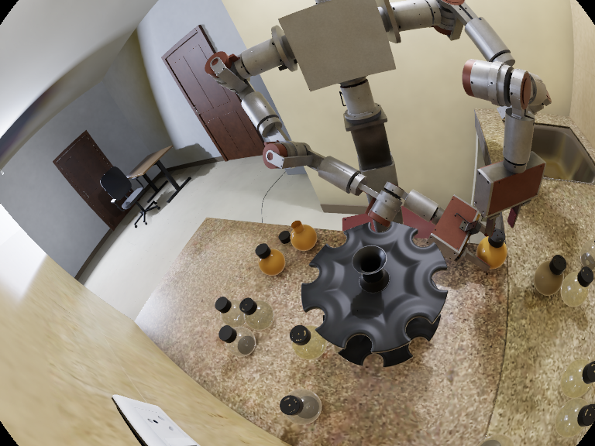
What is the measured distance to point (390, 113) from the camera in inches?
48.36

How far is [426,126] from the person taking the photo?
1.179 metres

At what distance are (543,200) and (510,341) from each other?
47.3cm

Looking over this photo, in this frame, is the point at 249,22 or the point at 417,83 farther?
the point at 249,22

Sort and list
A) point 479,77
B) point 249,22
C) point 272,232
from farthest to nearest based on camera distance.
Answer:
point 249,22
point 272,232
point 479,77

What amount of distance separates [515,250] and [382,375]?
46.3 cm

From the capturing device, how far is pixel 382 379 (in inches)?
16.60

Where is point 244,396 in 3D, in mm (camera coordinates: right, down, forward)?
(-132, 429, 496)

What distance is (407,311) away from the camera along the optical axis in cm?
30.4

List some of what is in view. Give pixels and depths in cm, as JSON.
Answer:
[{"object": "orange spice jar", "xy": [490, 252], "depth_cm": 43.8}, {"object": "beige spice jar", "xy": [544, 283], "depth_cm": 33.2}, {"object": "black rotating spice rack", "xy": [356, 285], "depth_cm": 37.3}]

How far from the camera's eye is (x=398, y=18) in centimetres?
50.7

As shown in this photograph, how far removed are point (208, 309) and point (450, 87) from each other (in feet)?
4.767

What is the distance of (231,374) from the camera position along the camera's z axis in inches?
21.69

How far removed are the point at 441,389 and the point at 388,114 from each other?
1316 mm

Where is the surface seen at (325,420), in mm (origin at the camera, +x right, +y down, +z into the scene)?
(58, 417, 399)

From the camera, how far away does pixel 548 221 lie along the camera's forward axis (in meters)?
0.447

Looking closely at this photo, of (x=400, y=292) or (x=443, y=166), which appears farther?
(x=443, y=166)

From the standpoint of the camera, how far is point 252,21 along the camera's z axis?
107.2cm
